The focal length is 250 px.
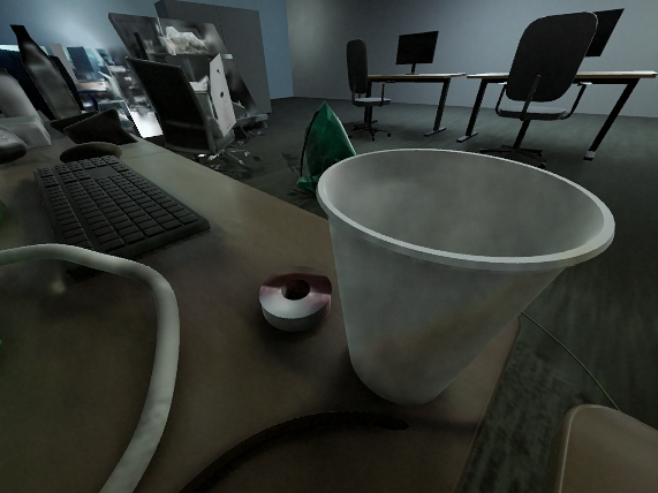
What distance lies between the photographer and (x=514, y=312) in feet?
0.249

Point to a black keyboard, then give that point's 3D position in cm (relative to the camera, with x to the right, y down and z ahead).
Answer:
[90, 196], at (-33.5, -6.9, 33.6)

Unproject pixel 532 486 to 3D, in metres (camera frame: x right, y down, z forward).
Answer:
(0.506, 0.600, 0.607)

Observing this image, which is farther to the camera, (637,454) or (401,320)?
(637,454)

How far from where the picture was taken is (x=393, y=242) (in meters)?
0.062

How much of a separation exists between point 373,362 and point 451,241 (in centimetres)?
7.5

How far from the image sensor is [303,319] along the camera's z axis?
0.163 m

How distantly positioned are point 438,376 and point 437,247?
0.221ft

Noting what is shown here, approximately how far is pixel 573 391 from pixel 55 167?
1.460 metres

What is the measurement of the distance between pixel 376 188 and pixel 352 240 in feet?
0.202

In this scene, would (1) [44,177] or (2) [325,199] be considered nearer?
(2) [325,199]

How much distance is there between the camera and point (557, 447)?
0.401 ft

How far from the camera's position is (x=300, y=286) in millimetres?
196

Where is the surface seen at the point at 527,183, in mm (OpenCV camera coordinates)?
(78, -24, 101)

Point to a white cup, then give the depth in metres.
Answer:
(440, 243), 0.139 metres

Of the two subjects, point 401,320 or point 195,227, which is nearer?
point 401,320

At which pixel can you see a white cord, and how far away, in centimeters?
[148, 427], 10.8 centimeters

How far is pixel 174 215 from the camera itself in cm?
28.0

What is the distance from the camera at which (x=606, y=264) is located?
131.8 cm

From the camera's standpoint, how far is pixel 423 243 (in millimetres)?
144
